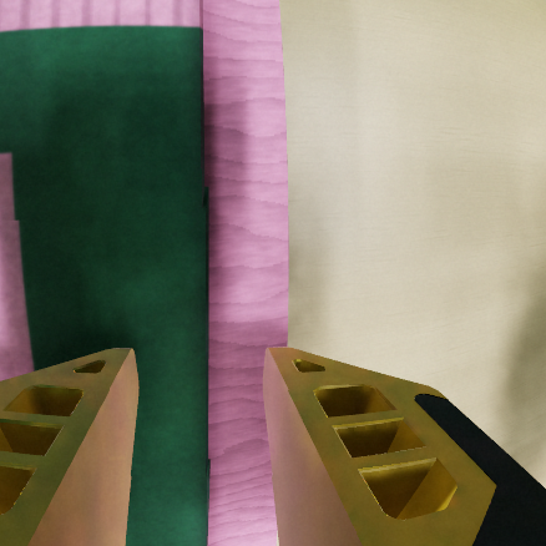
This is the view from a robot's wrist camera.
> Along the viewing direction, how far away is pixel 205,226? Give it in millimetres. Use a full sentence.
Pixel 205,226 sits 100mm from the camera.
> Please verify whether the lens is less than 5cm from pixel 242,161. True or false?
False.
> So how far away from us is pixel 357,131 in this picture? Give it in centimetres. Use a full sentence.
From where the picture was taken, pixel 357,131 is about 19.1cm away.
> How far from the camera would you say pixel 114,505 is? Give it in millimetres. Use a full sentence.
Relative to the camera, pixel 114,505 sits at a depth of 70mm.
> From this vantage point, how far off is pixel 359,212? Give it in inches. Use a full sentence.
Pixel 359,212 sits 7.9in from the camera.
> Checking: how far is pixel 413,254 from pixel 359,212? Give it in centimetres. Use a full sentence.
The straight-line distance between pixel 413,254 and pixel 359,212 is 4.0cm.
